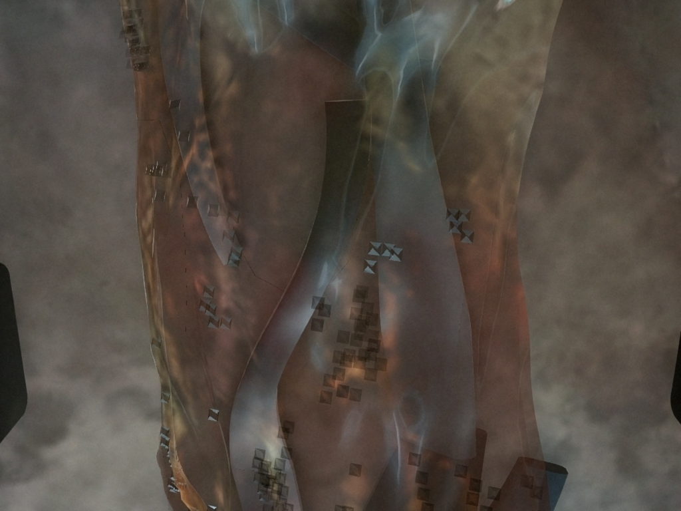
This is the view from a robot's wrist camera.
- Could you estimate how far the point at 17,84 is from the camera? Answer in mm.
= 118
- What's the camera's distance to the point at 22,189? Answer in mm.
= 123
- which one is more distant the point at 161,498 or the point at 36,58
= point at 161,498
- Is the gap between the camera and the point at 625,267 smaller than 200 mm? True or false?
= True.
